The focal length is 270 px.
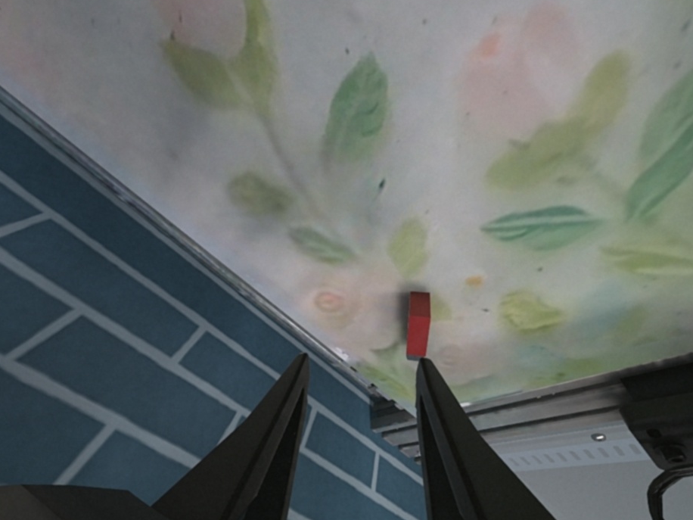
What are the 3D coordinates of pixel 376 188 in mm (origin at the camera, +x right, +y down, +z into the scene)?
(16, -35, 135)

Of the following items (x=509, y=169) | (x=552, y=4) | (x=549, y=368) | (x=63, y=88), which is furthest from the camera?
(x=549, y=368)

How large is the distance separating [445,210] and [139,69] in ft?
0.528

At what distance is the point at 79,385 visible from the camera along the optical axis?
0.156m

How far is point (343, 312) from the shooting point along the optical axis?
0.189m

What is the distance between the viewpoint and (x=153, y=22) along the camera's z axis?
120mm

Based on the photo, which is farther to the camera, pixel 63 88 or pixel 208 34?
pixel 63 88

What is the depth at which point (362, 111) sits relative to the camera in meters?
0.118

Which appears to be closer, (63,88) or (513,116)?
(513,116)

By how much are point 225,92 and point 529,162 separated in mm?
141

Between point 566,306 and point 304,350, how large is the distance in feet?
0.735

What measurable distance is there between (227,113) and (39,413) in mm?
182

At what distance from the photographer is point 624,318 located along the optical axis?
140 mm

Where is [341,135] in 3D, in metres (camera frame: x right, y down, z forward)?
(-0.002, -0.057, 0.126)

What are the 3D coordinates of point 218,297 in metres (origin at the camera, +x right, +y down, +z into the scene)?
(-0.114, 0.034, 0.242)

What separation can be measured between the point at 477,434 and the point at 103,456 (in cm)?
19.7

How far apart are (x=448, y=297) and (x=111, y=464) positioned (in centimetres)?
21.2

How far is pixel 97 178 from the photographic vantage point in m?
0.220

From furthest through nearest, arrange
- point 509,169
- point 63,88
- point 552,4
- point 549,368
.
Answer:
point 549,368 → point 63,88 → point 509,169 → point 552,4

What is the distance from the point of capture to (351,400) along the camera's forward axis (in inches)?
11.22

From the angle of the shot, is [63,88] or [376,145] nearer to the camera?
[376,145]

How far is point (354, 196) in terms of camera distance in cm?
14.0

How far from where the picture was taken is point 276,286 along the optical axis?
19.0 centimetres
